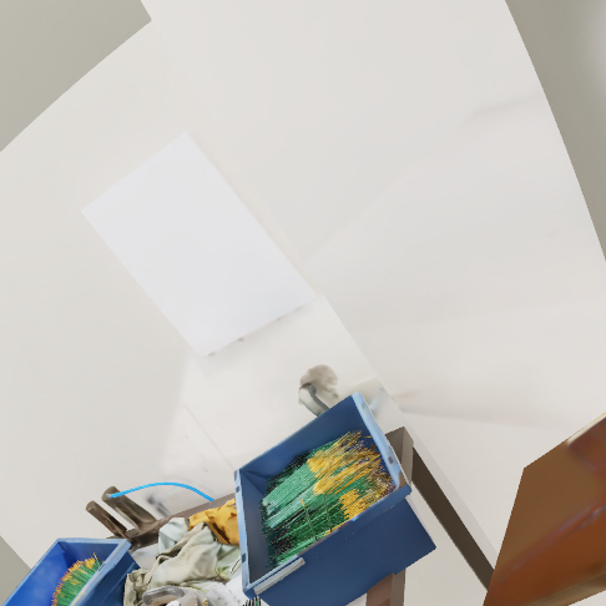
In this image, the depth of the blue crate at pixel column 369, row 561 is roughly 0.96 metres.
As far as I can tell, point column 273, row 460 is 1.33 metres from the camera.
Of the two, point column 309, row 475 and point column 44, row 589, the farther is point column 44, row 589.
Relative to the camera, point column 130, row 570 sits at a depth of 1.34 metres.
Measured in 3D, the distance from point column 278, row 493 to the blue crate at pixel column 369, row 561 is 0.31 metres.
The picture puts point column 225, row 565 at a depth of 1.24 metres.
In this image, the depth of point column 183, row 580 is roughly 1.24 metres.
